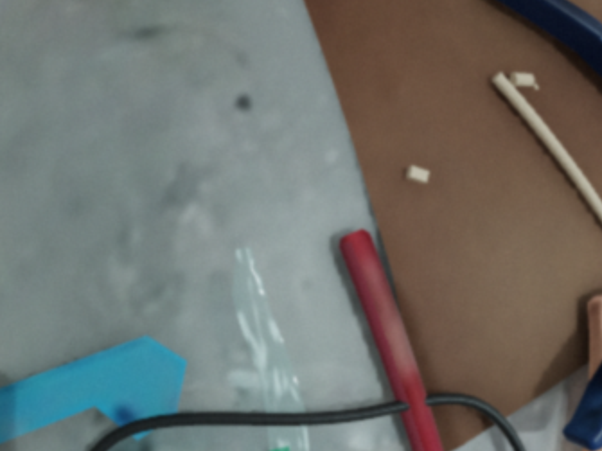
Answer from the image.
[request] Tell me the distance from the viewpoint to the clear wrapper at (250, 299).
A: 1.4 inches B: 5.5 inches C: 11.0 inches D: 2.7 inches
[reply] B
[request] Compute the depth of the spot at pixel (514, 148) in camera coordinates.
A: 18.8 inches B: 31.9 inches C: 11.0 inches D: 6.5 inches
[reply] D
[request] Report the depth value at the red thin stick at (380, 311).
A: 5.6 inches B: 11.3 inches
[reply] A
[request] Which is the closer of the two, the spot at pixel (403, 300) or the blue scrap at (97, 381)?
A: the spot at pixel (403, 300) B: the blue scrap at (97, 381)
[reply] B
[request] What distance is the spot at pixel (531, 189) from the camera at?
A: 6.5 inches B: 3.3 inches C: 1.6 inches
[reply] A
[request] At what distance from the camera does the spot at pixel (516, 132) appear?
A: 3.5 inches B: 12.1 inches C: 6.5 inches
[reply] C
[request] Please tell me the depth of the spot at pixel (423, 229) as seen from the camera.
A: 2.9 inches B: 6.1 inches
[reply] B
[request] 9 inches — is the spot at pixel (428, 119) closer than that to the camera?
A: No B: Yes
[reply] B
